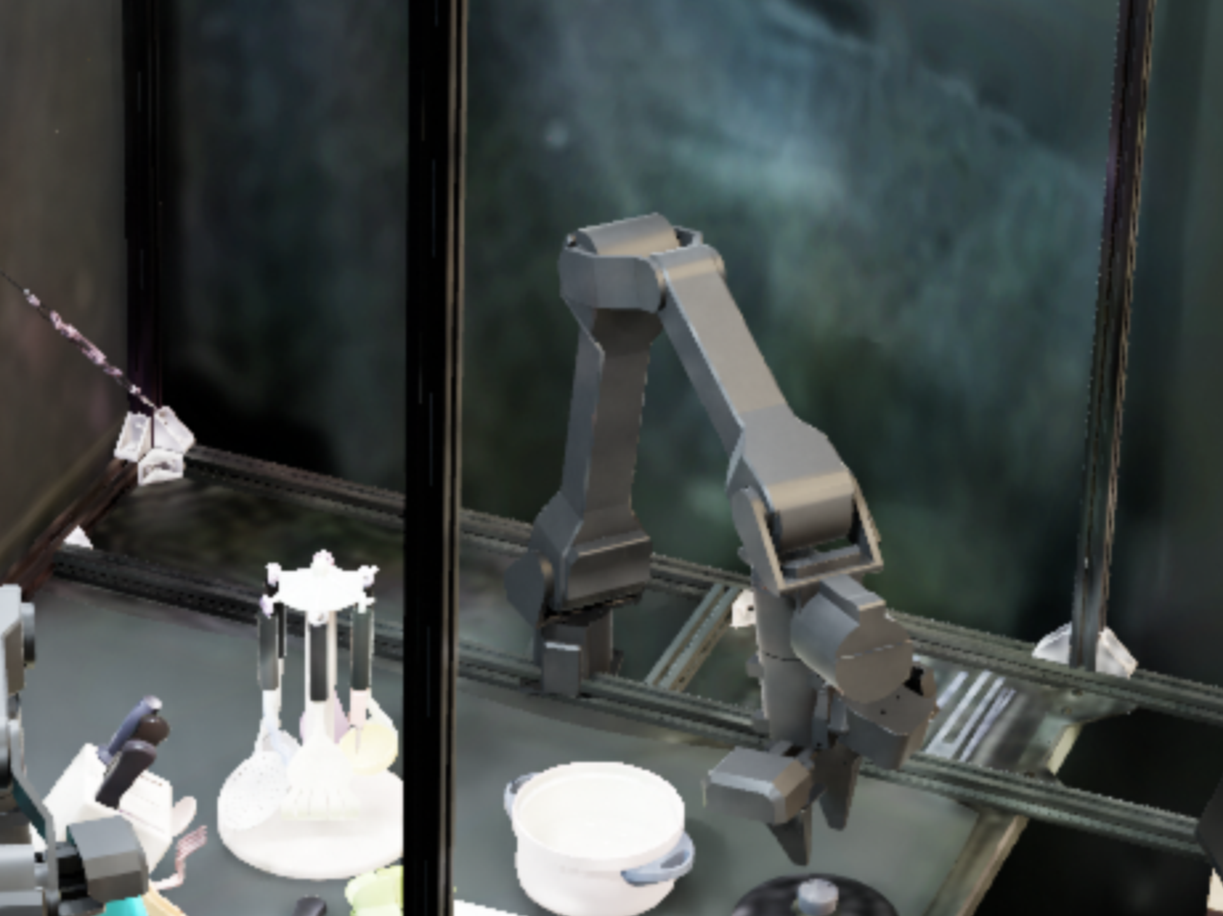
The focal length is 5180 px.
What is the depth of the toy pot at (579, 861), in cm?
346.4
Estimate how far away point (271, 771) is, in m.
3.509
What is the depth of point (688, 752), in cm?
363.5
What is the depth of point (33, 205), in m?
3.696
